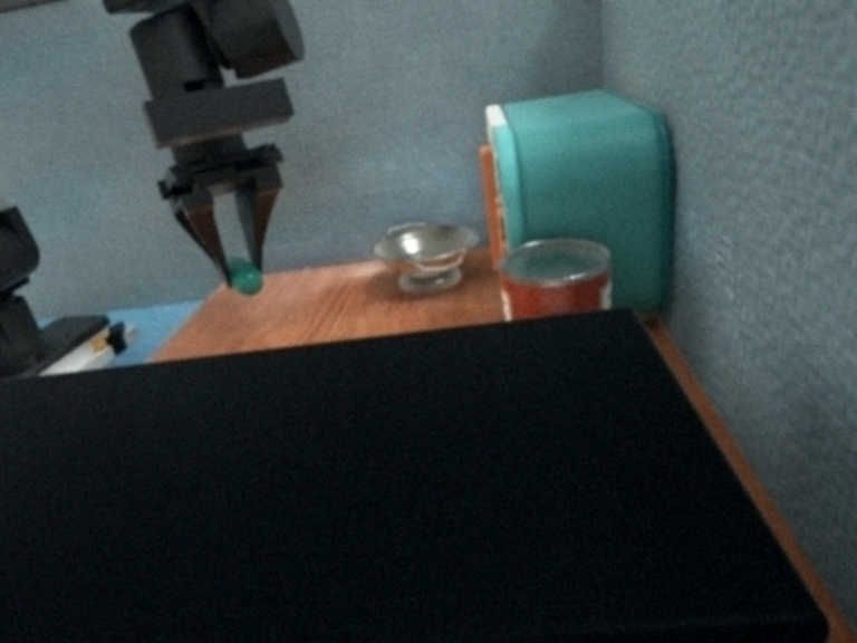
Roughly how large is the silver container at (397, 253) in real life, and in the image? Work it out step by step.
Real size ≈ 8.4 cm
Edge pixels: (374, 258), (463, 258)
Size in the image = 463 - 374 = 89 px
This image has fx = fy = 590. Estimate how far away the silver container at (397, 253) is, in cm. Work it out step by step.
Distance = focal length · real size / size in the image = 590 · 8.4 / 89 = 55.7 cm
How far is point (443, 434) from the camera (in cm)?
18.6
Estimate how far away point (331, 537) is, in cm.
15.4
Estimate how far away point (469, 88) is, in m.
0.581
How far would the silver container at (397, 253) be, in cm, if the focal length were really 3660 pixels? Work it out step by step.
Distance = focal length · real size / size in the image = 3660 · 8.4 / 89 = 345.4 cm
